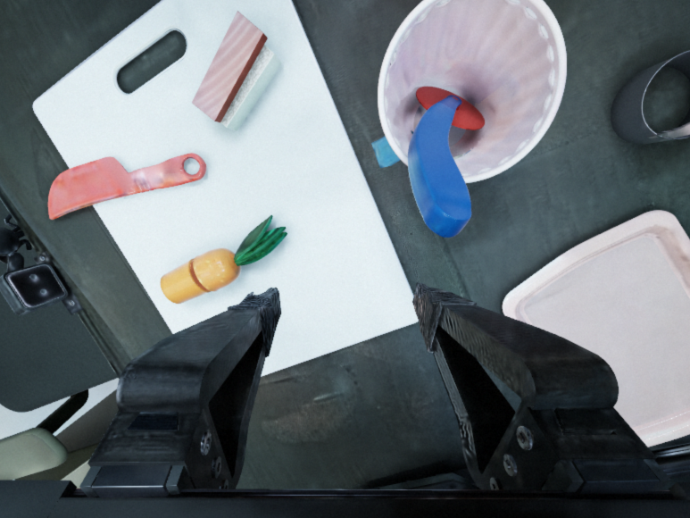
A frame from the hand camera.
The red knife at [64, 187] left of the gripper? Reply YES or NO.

YES

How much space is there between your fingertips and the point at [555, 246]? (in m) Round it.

0.25 meters

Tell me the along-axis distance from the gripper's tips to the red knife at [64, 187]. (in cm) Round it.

23 centimeters

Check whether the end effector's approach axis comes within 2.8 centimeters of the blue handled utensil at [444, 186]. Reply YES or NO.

NO

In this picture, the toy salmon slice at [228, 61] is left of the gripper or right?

Left

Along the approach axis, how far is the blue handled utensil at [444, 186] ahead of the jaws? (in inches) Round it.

2 inches

